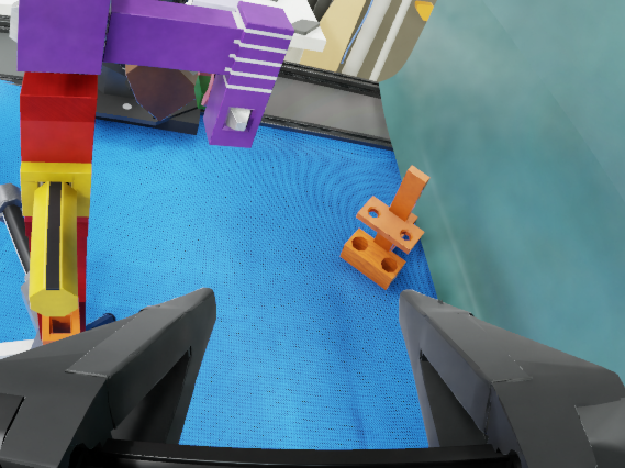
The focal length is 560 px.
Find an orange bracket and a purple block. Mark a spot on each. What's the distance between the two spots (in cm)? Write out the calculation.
Orange bracket: pixel (387, 223), depth ≈ 53.7 cm
Purple block: pixel (235, 62), depth ≈ 19.6 cm
Offset in the image plane ≈ 11.5 cm
Depth offset = 53.7 − 19.6 = 34.1 cm
Straight-line distance = √(offset in the image plane² + depth offset²) = √(11.5² + 34.1²) = 36.0 cm
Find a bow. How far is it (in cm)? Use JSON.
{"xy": [59, 138], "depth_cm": 20.6}
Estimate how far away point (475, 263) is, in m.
0.60
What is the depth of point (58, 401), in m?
0.08
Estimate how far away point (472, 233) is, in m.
0.62
